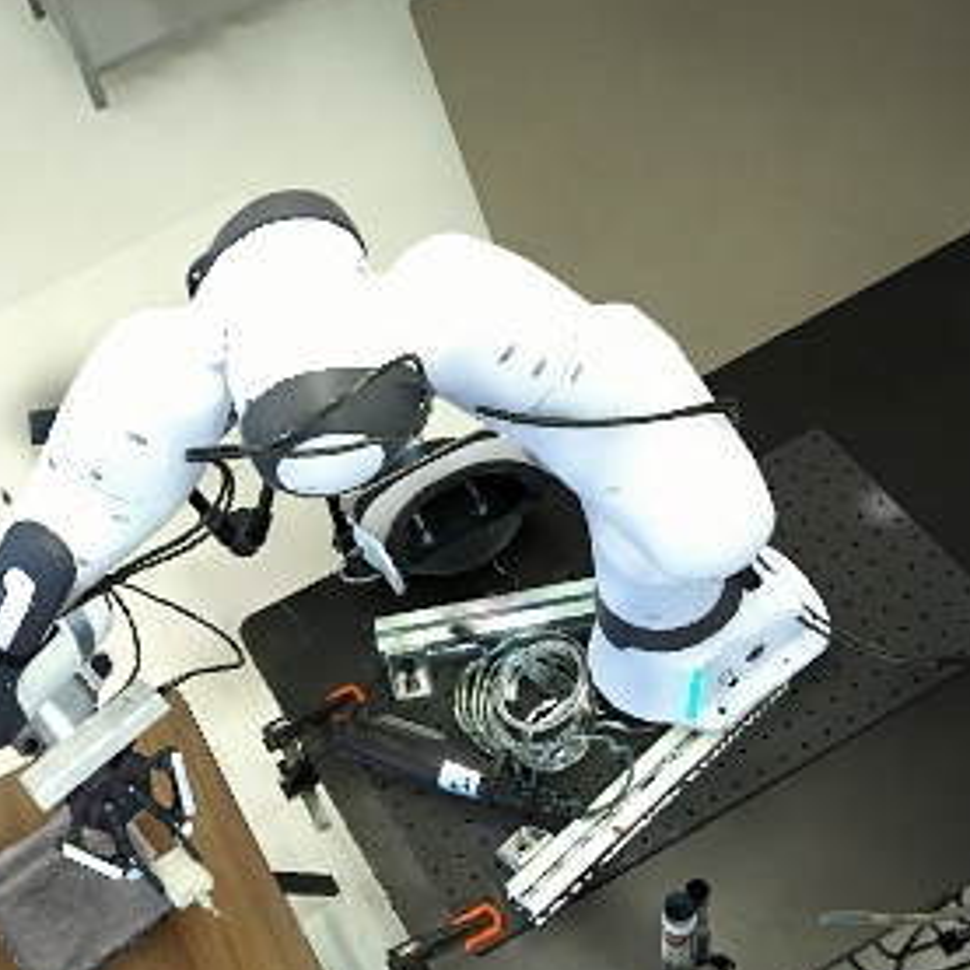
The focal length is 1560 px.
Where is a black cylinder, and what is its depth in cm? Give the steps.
Location: (460, 765)
Endpoints: (336, 723), (584, 805)
Size in pixels = √((584 − 336)² + (805 − 723)²) = 261 px
Real size ≈ 25.1 cm
Depth = focal length × real size ÷ size in pixels = 1560 × 25.1 ÷ 261 = 150.0 cm
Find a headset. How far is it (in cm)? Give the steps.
Location: (453, 477)
Endpoints: (416, 462), (467, 539)
Size in pixels = √((467 − 416)² + (539 − 462)²) = 92 px
Real size ≈ 9.4 cm
Depth = focal length × real size ÷ size in pixels = 1560 × 9.4 ÷ 92 = 159.4 cm
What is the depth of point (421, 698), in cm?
155.1
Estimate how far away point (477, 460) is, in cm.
157.1
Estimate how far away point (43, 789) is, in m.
1.279
